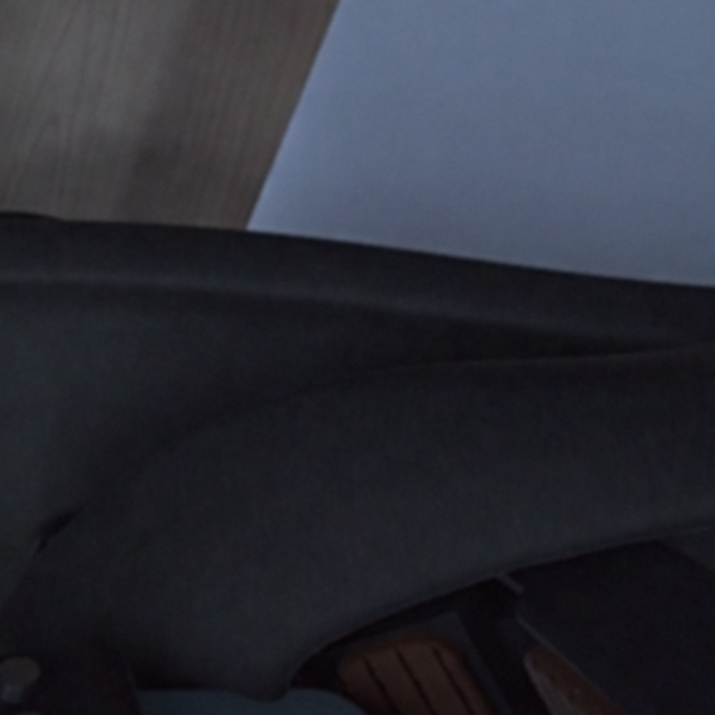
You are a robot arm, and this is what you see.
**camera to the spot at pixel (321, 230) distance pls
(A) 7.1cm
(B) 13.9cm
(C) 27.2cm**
C

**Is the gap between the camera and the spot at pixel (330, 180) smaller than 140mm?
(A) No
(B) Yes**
A

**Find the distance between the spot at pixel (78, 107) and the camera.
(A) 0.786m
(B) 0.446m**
B

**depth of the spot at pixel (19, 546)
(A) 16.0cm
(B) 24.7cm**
A

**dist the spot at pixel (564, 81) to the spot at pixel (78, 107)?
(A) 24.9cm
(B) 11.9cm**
A

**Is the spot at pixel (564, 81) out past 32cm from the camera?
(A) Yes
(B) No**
B

